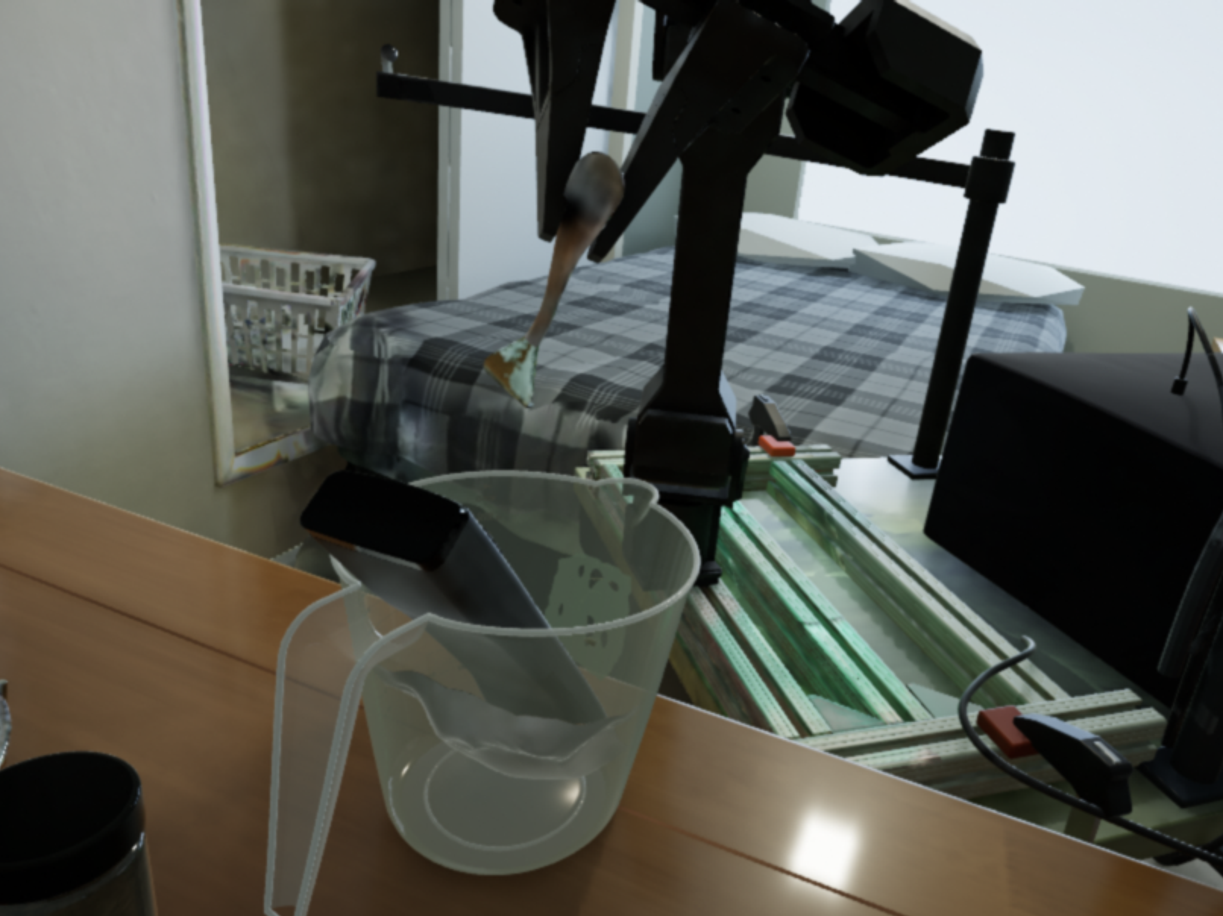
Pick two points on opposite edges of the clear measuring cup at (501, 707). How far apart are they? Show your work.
True span ≈ 12.9 cm
Endpoints: (274, 695), (649, 716)
Span in the image = √((649 - 274)² + (716 - 695)²) = 376 px
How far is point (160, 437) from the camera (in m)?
1.750
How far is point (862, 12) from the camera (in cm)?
27.2
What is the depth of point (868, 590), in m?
0.818
